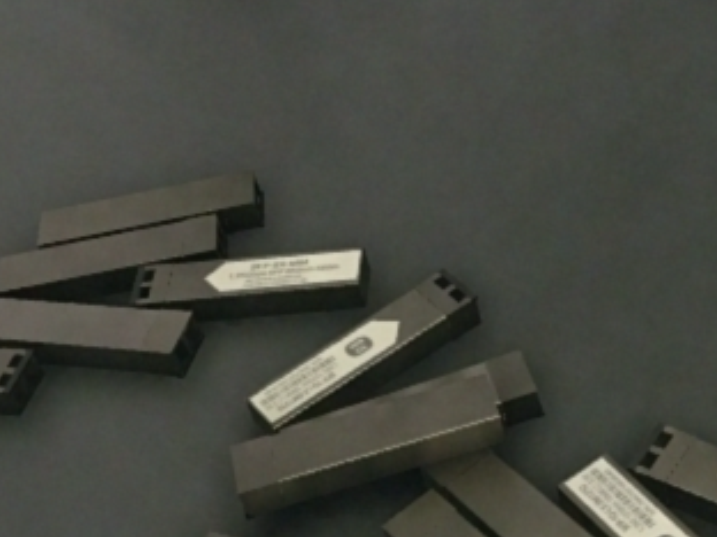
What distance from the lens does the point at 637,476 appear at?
31.9 cm

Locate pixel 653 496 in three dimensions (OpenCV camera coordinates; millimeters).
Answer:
(60, 47, 313)

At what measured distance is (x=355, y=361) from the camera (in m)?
0.36

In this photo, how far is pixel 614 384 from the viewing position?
34.9 centimetres

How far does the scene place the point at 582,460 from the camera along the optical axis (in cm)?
33.5

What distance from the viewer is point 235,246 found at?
41.2cm

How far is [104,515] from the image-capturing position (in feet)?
1.17

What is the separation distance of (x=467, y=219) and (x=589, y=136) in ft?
0.14

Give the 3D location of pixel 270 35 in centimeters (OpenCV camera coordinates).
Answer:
(-2.6, -6.9, 47.9)

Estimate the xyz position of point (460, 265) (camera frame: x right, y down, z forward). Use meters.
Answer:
(0.025, -0.001, 0.388)

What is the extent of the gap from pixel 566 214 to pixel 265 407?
0.09m

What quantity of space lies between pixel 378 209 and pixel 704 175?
8.5 centimetres

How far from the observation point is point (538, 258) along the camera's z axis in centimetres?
38.4

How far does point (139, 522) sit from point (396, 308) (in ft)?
0.25

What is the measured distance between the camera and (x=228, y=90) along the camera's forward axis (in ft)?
1.52

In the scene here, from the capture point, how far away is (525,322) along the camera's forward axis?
0.37m
